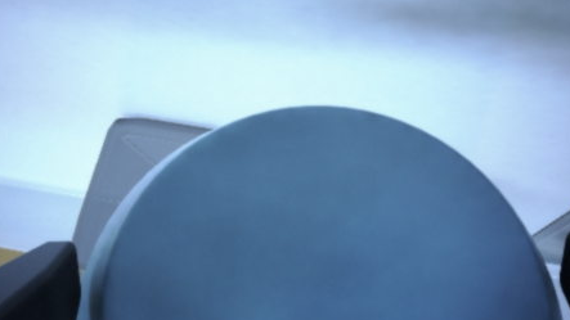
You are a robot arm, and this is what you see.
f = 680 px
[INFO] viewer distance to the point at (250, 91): 240 millimeters
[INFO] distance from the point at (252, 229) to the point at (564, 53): 100 millimeters
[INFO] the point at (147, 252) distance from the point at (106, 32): 122 millimeters
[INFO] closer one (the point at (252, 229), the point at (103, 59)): The point at (252, 229)
